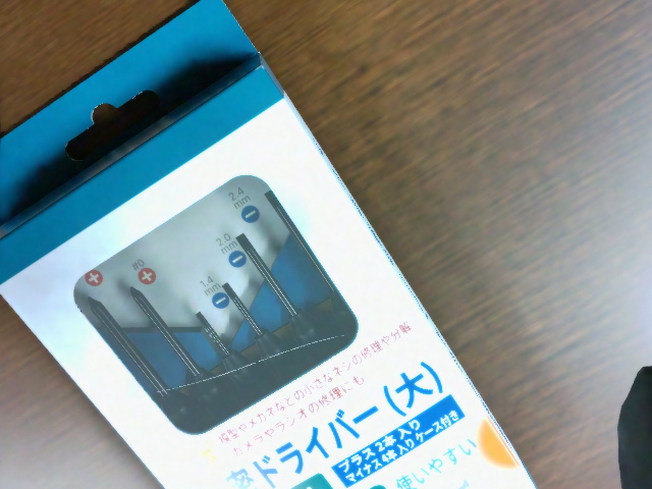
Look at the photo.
pixel (443, 247) distance from lens ... 170 millimetres
pixel (617, 148) distance from lens ... 165 millimetres
pixel (83, 211) distance from lens ... 143 millimetres
pixel (582, 186) distance from lens ... 168 millimetres
pixel (262, 155) distance from lens ... 141 millimetres
pixel (336, 58) distance from lens ... 156 millimetres
pixel (72, 28) camera range ... 152 millimetres
